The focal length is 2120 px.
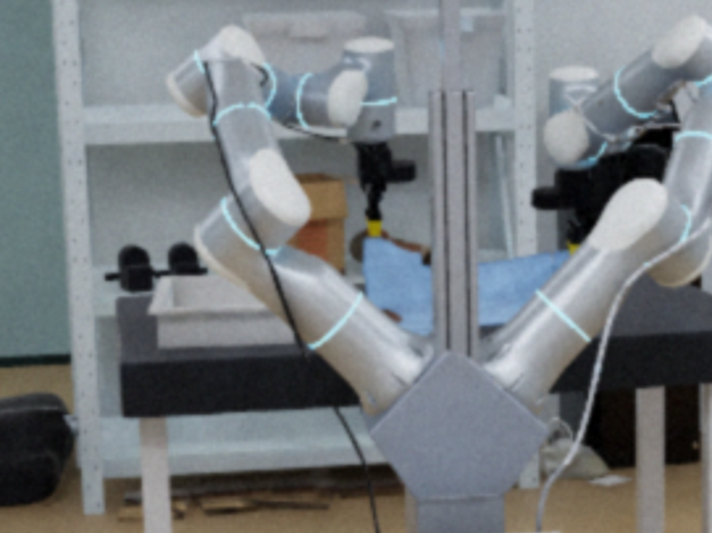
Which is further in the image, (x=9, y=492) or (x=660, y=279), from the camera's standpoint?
(x=9, y=492)

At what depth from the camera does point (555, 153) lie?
13.315 feet

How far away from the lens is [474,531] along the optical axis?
3536 millimetres

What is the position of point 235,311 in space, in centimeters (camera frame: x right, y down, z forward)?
(-22.1, 8.2, 390.8)

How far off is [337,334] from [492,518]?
0.407 m

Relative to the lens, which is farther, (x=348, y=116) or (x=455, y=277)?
(x=348, y=116)

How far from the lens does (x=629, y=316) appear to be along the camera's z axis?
4.099 m

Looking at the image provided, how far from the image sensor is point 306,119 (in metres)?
4.084

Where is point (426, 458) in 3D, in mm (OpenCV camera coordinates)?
(117, 316, 3494)

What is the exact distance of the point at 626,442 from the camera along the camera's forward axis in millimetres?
5806

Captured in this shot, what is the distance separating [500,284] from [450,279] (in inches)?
33.23

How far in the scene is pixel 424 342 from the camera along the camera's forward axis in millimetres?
3528

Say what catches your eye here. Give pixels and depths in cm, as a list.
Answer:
- cardboard scraps (306, 489): 567.0 cm

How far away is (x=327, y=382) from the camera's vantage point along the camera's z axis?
3847 millimetres

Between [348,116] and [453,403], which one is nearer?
[453,403]

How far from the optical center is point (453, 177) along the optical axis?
3.421 m

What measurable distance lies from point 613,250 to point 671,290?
0.884 meters

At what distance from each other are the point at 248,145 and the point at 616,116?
31.02 inches
